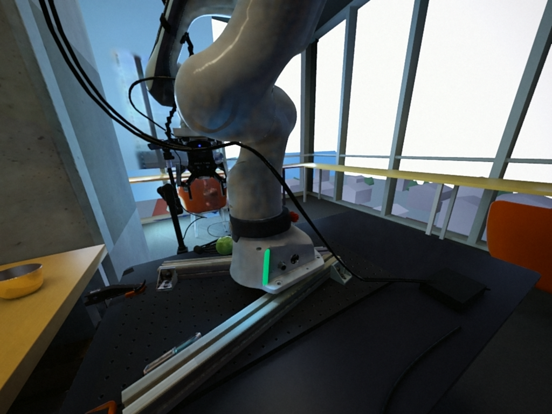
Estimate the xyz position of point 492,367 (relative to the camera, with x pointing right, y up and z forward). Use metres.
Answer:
(1.080, -0.798, 0.901)

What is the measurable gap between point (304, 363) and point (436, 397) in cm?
18.2

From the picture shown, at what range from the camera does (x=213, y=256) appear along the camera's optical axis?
0.60 meters

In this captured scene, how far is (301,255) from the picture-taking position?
0.40 meters

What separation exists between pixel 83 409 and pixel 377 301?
20.79 inches

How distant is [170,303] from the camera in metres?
0.41

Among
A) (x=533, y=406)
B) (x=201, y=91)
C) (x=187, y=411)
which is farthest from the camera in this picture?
(x=533, y=406)

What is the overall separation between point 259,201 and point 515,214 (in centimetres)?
140.5

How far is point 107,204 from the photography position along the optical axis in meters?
0.83

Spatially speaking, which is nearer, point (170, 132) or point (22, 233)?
point (170, 132)

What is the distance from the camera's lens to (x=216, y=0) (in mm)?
332

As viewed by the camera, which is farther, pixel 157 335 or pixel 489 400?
pixel 489 400

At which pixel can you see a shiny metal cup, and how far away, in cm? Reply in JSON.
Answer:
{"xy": [25, 281], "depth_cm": 44.8}

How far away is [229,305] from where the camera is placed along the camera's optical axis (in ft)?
1.30

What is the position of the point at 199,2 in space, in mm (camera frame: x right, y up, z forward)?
(-140, 371, 329)

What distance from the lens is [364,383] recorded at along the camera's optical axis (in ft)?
0.89

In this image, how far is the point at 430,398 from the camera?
0.825 feet

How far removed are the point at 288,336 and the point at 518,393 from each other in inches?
51.30
